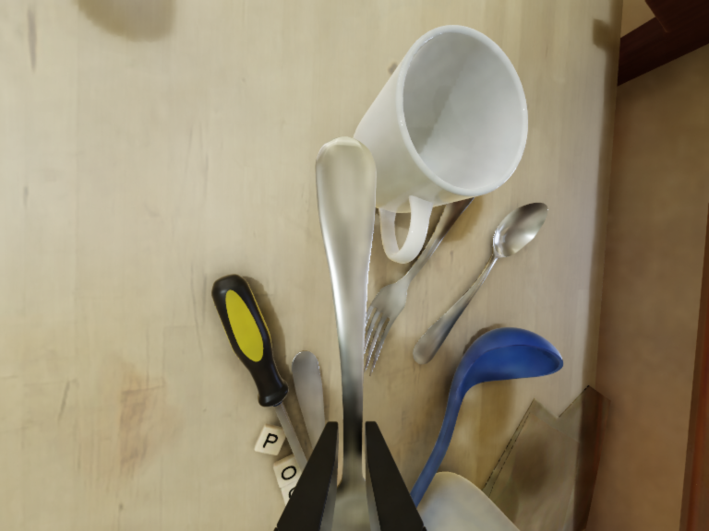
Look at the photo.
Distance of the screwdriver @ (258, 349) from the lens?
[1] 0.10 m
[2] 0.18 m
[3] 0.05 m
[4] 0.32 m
2
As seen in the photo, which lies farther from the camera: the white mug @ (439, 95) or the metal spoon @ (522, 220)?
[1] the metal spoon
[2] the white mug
1
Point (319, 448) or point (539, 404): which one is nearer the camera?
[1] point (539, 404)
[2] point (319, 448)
2
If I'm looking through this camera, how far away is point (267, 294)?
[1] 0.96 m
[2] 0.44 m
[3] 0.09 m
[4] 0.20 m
4
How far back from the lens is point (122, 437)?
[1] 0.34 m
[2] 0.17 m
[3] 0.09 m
2
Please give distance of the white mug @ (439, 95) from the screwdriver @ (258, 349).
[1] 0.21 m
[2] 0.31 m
1
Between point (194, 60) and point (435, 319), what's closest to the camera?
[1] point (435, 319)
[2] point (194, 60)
2
